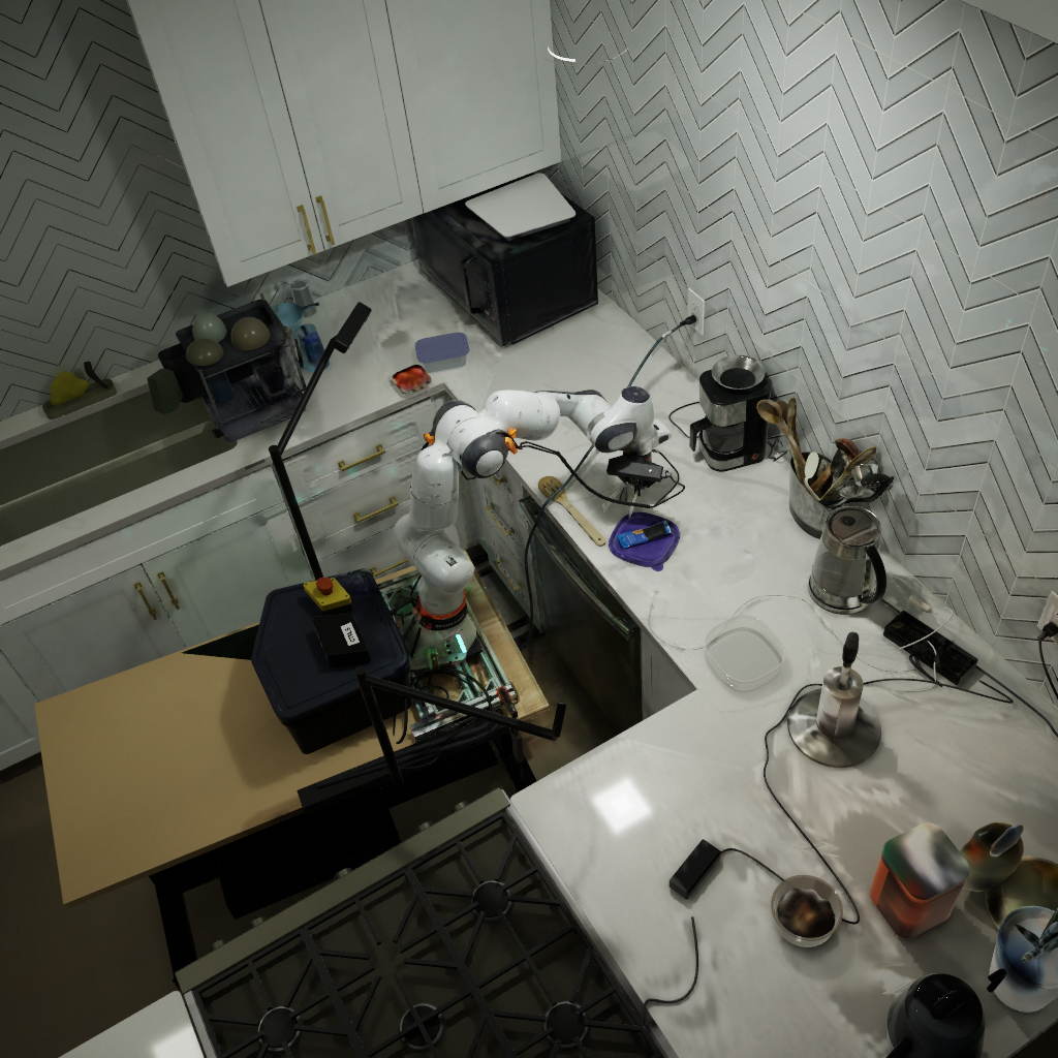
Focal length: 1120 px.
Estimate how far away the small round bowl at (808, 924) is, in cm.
208.4
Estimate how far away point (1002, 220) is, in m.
2.03
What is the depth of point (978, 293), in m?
2.16
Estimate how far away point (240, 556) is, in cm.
349.7
